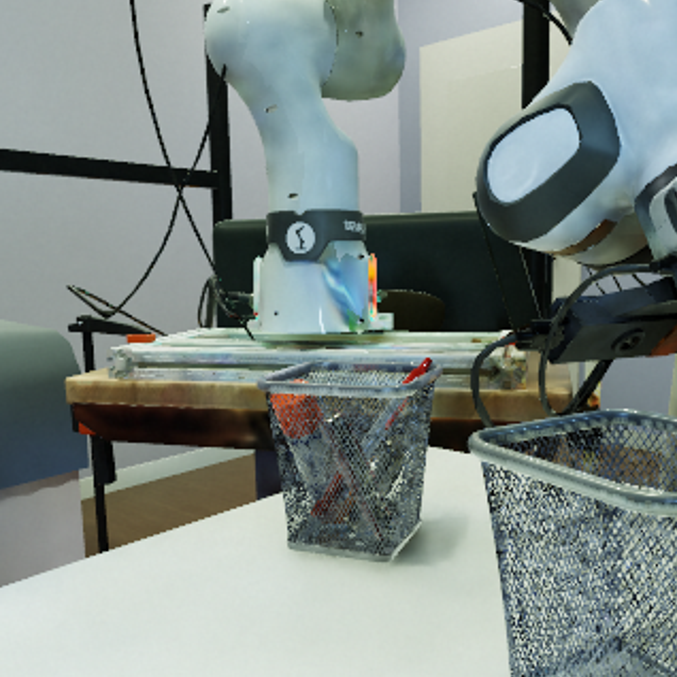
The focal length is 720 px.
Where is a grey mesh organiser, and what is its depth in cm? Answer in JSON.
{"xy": [328, 546], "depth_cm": 45.4}
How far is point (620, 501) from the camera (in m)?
0.213
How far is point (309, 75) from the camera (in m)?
0.791
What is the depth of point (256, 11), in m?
0.752
